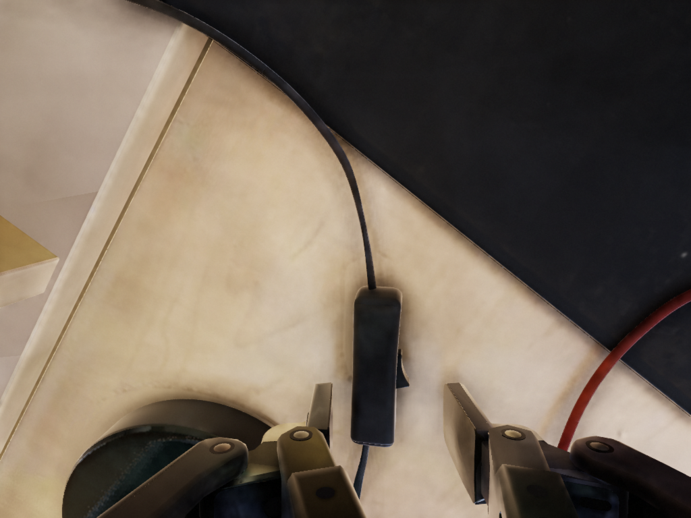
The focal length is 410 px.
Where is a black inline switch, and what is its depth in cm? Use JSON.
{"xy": [370, 422], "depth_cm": 14.6}
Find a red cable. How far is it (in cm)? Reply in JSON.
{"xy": [652, 322], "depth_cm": 13.4}
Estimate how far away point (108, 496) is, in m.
0.171
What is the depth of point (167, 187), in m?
0.157
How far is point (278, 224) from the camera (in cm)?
15.3
